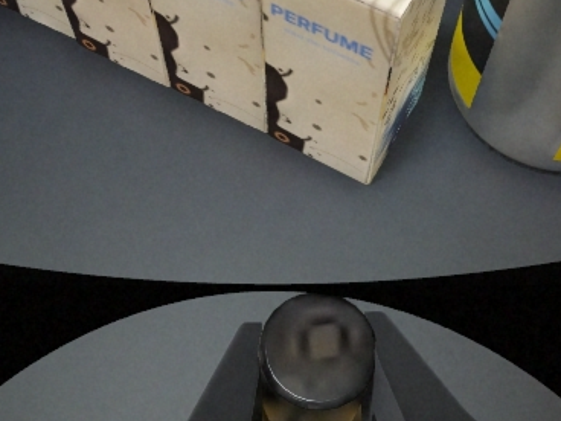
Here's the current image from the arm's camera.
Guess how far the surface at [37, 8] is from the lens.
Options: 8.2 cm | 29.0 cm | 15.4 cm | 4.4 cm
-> 29.0 cm
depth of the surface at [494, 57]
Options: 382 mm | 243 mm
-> 243 mm
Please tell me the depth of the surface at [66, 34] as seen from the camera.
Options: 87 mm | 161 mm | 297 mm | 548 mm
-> 297 mm
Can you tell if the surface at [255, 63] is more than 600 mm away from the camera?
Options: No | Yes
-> No
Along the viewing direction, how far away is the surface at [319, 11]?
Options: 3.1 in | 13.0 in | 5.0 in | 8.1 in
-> 8.1 in
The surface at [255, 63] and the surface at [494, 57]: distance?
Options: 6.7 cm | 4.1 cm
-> 6.7 cm
